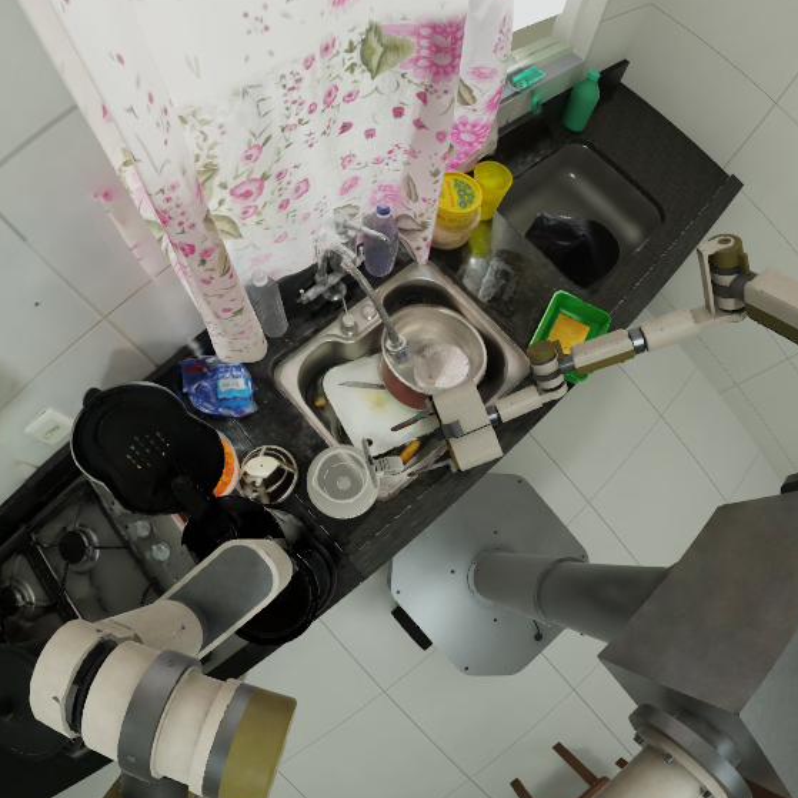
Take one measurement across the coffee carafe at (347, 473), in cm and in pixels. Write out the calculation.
Real size: about 14.1 cm
Endpoints: (322, 451), (375, 498)
Size in pixels = sqrt((375 - 322)^2 + (498 - 451)^2) = 71 px
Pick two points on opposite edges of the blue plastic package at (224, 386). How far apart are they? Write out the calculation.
Real size: about 16.2 cm
Endpoints: (182, 386), (255, 386)
Size in pixels = 255 - 182 = 73 px
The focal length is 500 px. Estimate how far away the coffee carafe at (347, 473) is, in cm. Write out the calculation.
Depth = focal length * real size / size in pixels = 500 * 14.1 / 71 = 99.3 cm
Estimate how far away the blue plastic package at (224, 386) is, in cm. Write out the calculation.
Depth = focal length * real size / size in pixels = 500 * 16.2 / 73 = 111.0 cm
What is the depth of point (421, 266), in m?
1.222
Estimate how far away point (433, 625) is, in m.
1.451
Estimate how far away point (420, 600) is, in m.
1.476
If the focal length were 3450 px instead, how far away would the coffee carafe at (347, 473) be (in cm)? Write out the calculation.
Depth = focal length * real size / size in pixels = 3450 * 14.1 / 71 = 685.1 cm
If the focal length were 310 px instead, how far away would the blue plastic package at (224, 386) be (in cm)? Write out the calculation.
Depth = focal length * real size / size in pixels = 310 * 16.2 / 73 = 68.8 cm
